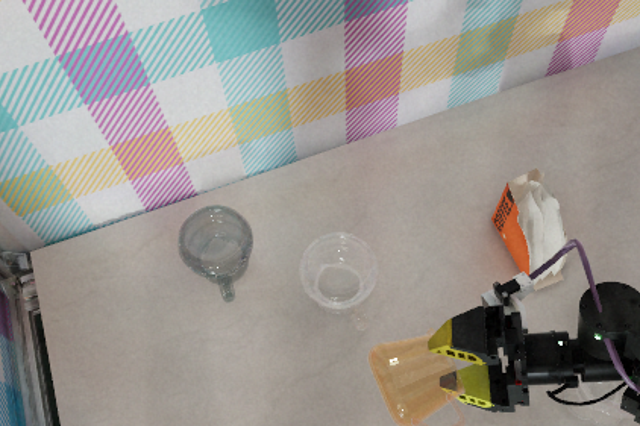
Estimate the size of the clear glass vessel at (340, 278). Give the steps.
Physical size: about 10.4 cm
Edges: (298, 270), (374, 285)
Size in pixels = sqrt((374 - 298)^2 + (285 - 270)^2) = 77 px
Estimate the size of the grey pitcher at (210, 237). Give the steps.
Physical size: about 12.2 cm
Edges: (187, 216), (245, 269)
Size in pixels = sqrt((245 - 187)^2 + (269 - 216)^2) = 79 px
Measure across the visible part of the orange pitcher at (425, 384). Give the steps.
Physical size: about 8.7 cm
Edges: (383, 402), (457, 371)
Size in pixels = sqrt((457 - 383)^2 + (402 - 371)^2) = 80 px
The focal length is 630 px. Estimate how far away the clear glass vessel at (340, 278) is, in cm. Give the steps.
Depth = focal length * physical size / size in pixels = 630 * 10.4 / 77 = 85.1 cm
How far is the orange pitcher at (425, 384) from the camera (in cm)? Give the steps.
Depth = focal length * physical size / size in pixels = 630 * 8.7 / 80 = 68.5 cm
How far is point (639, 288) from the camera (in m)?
0.896
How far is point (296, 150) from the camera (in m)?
1.022
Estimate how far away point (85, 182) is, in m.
0.932
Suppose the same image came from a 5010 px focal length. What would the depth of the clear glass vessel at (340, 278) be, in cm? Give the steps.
Depth = focal length * physical size / size in pixels = 5010 * 10.4 / 77 = 676.7 cm
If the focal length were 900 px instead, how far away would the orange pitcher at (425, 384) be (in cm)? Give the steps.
Depth = focal length * physical size / size in pixels = 900 * 8.7 / 80 = 97.9 cm
